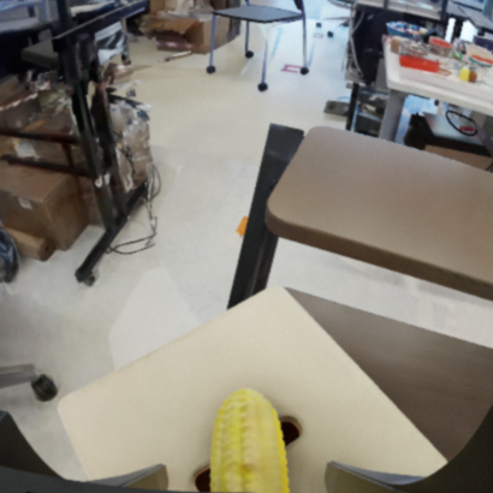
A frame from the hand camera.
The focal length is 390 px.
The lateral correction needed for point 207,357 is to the left.
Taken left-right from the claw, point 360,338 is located 10.6 centimeters to the right.
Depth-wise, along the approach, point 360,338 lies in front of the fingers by 18.8 centimeters.
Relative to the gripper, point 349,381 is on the right.
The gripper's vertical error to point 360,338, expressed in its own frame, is 5.2 centimeters down.
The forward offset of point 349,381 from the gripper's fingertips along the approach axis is 5.4 centimeters.
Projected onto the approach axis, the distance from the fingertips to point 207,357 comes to 6.9 centimeters.
